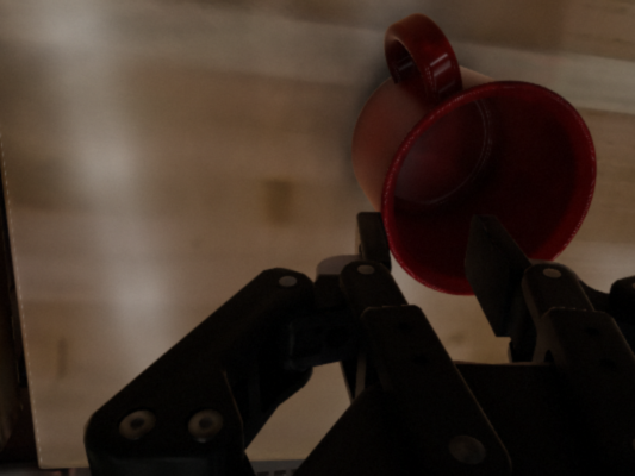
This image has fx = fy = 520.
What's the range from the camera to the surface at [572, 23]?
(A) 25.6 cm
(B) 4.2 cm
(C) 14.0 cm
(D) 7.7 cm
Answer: A
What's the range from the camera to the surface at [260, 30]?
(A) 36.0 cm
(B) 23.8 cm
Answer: B
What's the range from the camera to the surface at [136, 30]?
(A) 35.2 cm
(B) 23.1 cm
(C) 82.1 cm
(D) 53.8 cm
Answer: B
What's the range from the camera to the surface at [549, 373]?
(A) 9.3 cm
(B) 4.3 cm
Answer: A
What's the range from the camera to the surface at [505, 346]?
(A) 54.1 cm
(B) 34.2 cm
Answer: B
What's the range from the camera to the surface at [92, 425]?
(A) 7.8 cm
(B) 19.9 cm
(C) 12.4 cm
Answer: A
